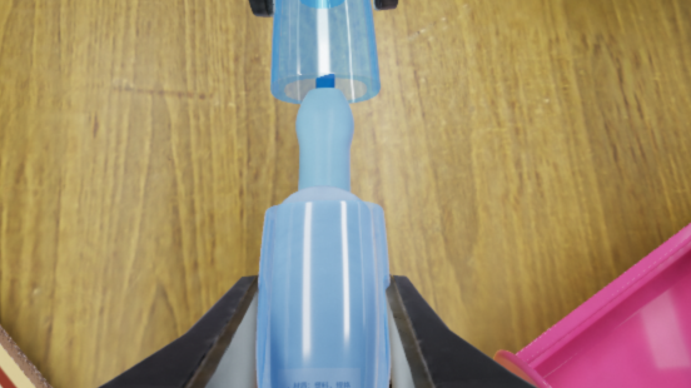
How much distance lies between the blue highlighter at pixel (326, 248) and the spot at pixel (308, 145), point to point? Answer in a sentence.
A straight line from the blue highlighter at pixel (326, 248) to the spot at pixel (308, 145) would be 24mm long.
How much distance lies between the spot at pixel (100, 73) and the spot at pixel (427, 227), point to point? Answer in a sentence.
A straight line from the spot at pixel (100, 73) to the spot at pixel (427, 227) would be 173mm long.
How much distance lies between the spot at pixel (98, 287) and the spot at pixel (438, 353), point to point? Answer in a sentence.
A straight line from the spot at pixel (98, 287) to the spot at pixel (438, 353) would be 229mm long.
